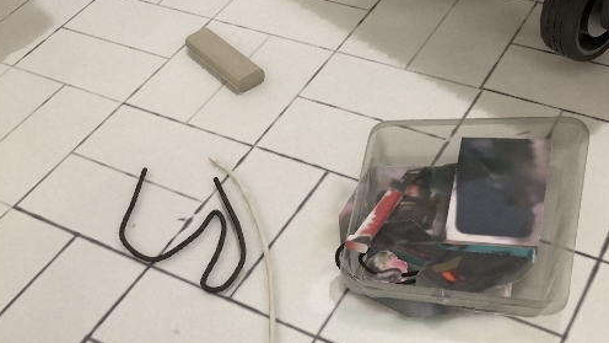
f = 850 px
The black cable near (224, 221) lies at roughly 907 millimetres from the camera.
Measured from the camera, the dark rectangular slab near (500, 194) is 855 millimetres away.
The range from the camera to the cream cord near (271, 332) is 799 millimetres.
The depth of the beige-brown block near (248, 79) is 1062 millimetres.
The z-distance from the camera to point (305, 130) is 1007 millimetres.
From where the picture was taken, point (267, 64) is about 1108 millimetres away.
The image puts point (131, 299) at a depth of 853 millimetres.
